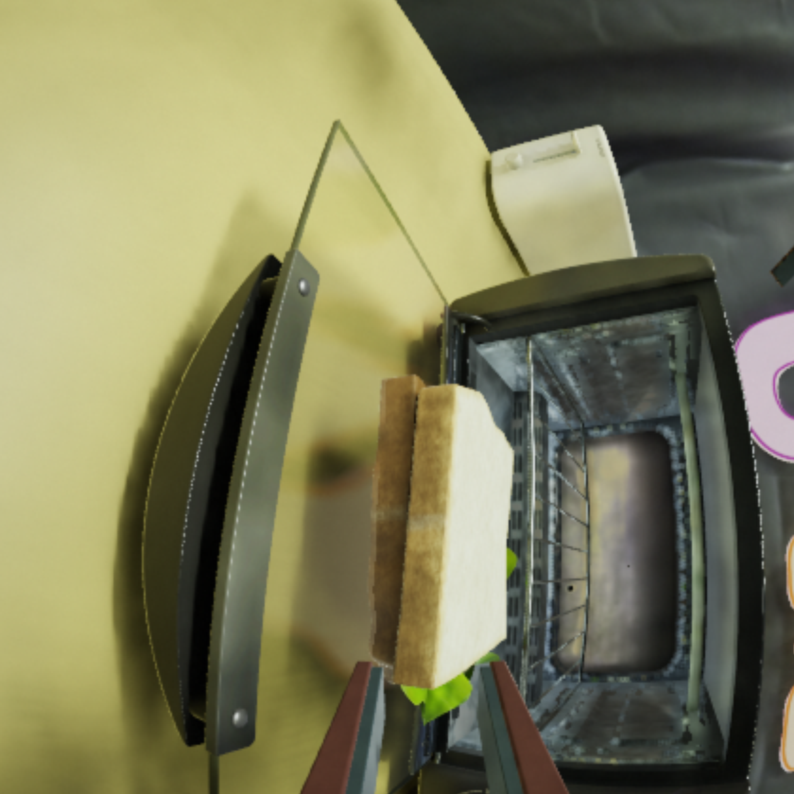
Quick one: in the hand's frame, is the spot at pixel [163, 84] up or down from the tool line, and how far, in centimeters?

Up by 21.9cm.

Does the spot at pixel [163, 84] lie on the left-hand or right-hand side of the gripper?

Left.

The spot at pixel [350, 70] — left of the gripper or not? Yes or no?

Yes.

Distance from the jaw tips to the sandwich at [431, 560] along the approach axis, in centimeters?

About 4.2cm.

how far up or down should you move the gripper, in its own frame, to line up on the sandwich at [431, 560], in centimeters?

Up by 2.8cm.

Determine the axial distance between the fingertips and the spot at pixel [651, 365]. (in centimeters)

About 20.2cm.

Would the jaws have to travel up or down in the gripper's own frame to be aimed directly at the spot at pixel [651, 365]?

Up.

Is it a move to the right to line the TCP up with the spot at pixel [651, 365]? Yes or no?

Yes.

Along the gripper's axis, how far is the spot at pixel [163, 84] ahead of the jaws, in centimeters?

About 2.8cm.

